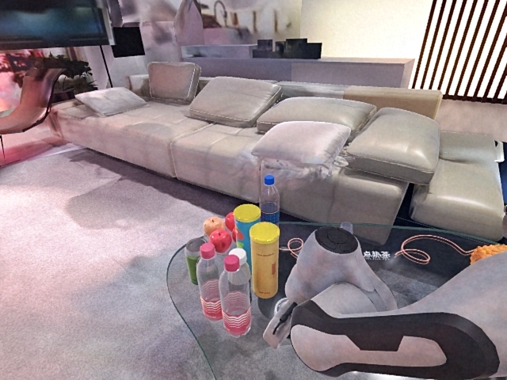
The span of the clear bottle seen at [236, 317] from edge to edge is 60 millimetres.
Out of the red apple seen at [224, 236] and the clear bottle seen at [236, 317], closest to the camera is the clear bottle.
The direct distance between the yellow chips can seen at [266, 274] and the red apple seen at [224, 236] works out to 210 millimetres.
The camera's distance to the yellow chips can seen at [266, 274] comes out to 680 millimetres.
